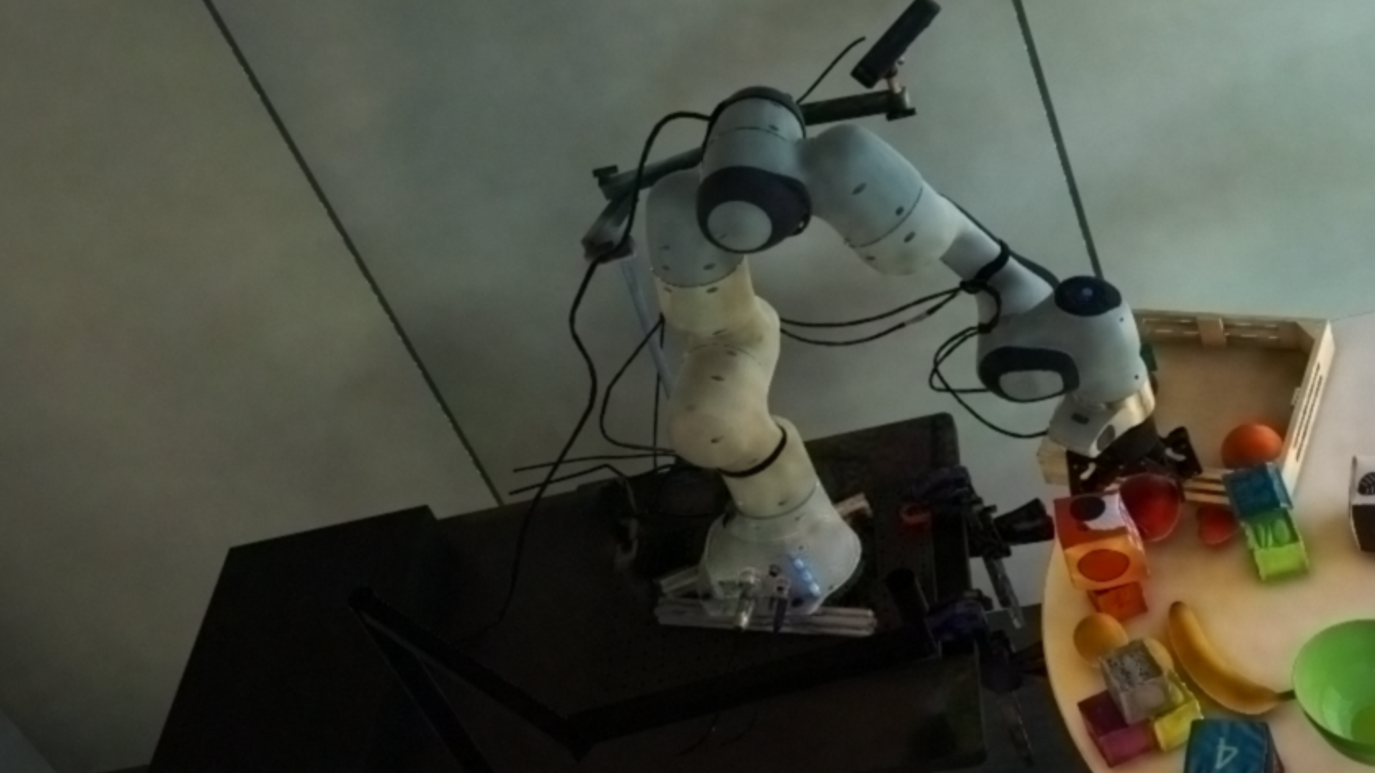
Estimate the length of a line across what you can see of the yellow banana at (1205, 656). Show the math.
Real span ≈ 14.6 cm
Opposite edges: (1169, 627), (1270, 708)
Span in pixels = sqrt((1270 - 1169)^2 + (708 - 627)^2) = 129 px
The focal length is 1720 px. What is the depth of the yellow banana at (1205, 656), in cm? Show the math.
Depth = focal length * real span / span in pixels = 1720 * 14.6 / 129 = 194.7 cm
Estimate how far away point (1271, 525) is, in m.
1.978
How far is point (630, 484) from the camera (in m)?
2.607
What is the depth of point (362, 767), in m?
2.236
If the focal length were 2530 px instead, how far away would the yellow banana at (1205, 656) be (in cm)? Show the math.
Depth = focal length * real span / span in pixels = 2530 * 14.6 / 129 = 286.3 cm
